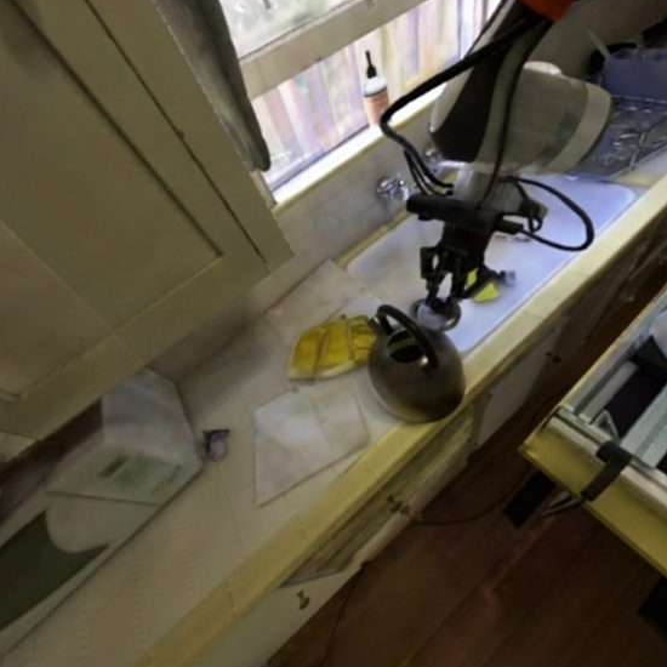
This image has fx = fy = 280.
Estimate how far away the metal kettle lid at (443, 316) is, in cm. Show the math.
True span ≈ 7.4 cm
Edge pixels: (420, 305), (457, 323)
Span in the image = √((457 - 420)² + (323 - 305)²) = 41 px
Distance from the camera = focal length × true span / span in the image = 280 × 7.4 / 41 = 50.5 cm
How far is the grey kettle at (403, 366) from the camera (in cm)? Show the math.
True span ≈ 19.4 cm
Edge pixels: (370, 349), (463, 397)
Span in the image = √((463 - 370)² + (397 - 349)²) = 105 px
Distance from the camera = focal length × true span / span in the image = 280 × 19.4 / 105 = 51.7 cm
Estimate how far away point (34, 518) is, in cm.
44.6
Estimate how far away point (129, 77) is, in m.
0.262
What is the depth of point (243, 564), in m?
0.518
